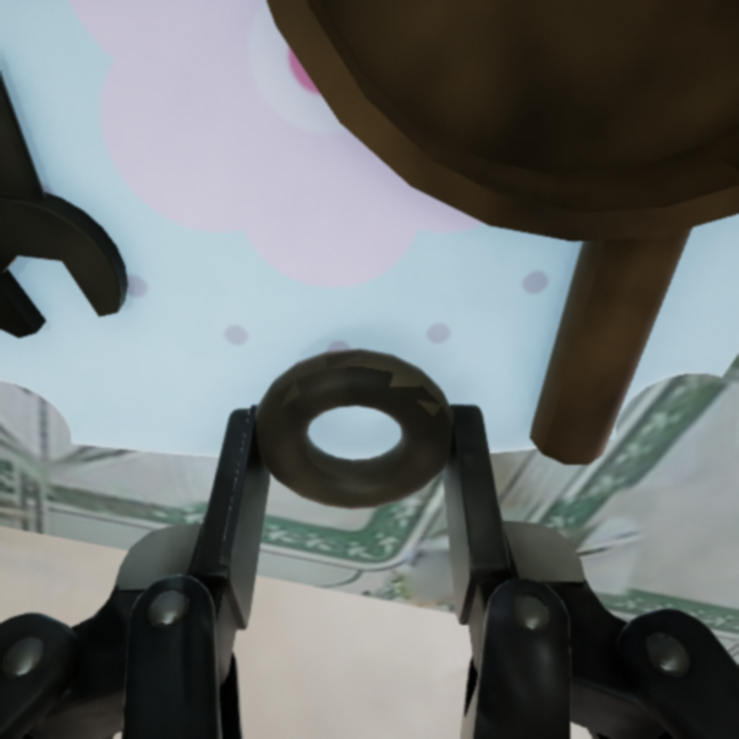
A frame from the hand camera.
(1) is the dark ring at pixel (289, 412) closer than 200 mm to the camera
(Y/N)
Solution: Y
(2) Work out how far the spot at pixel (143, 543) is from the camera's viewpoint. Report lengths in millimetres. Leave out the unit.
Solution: 98
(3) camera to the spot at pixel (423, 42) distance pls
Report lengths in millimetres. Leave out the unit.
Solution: 93
